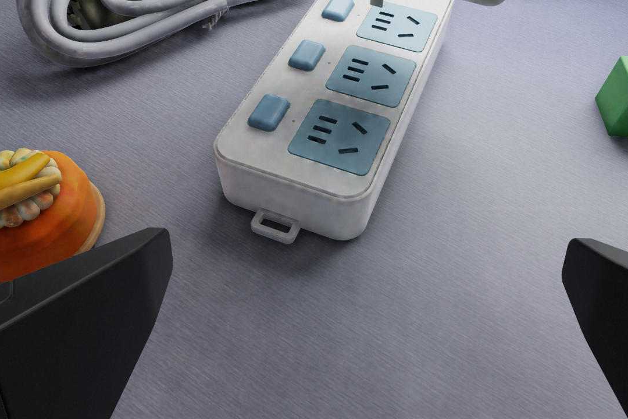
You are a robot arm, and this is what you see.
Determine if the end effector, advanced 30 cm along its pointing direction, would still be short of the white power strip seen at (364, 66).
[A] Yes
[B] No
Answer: [B] No
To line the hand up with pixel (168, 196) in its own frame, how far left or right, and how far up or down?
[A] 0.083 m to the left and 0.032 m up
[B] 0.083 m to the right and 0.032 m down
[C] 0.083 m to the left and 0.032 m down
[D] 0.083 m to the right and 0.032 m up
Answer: [C] 0.083 m to the left and 0.032 m down
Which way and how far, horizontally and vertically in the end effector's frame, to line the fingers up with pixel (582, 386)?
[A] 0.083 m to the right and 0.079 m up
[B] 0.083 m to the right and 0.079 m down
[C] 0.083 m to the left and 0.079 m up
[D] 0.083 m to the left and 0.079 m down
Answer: [B] 0.083 m to the right and 0.079 m down
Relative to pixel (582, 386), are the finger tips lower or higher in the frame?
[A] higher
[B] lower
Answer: [A] higher
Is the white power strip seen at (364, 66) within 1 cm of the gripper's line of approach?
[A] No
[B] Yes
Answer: [A] No
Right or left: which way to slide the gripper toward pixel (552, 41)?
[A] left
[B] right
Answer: [B] right
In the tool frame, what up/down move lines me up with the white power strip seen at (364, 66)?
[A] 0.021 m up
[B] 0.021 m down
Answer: [A] 0.021 m up
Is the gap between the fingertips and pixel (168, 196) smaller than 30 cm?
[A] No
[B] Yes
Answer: [B] Yes
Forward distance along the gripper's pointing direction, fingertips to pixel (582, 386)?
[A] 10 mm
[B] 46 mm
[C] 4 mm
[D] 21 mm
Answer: [B] 46 mm
